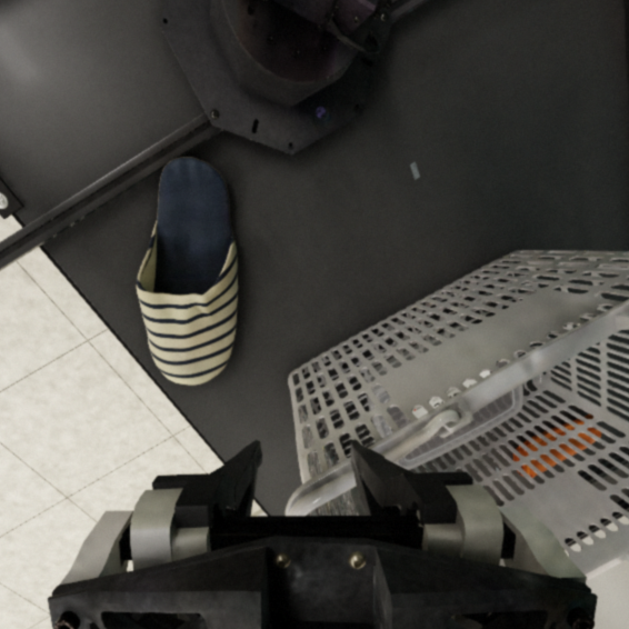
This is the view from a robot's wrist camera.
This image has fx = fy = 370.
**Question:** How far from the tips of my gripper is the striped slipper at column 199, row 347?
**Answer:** Roughly 253 mm

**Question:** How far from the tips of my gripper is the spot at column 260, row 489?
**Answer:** Roughly 414 mm

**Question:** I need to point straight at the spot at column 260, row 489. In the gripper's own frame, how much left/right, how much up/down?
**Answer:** Left by 58 mm and down by 231 mm

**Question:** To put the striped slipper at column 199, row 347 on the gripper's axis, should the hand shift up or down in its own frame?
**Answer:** Up

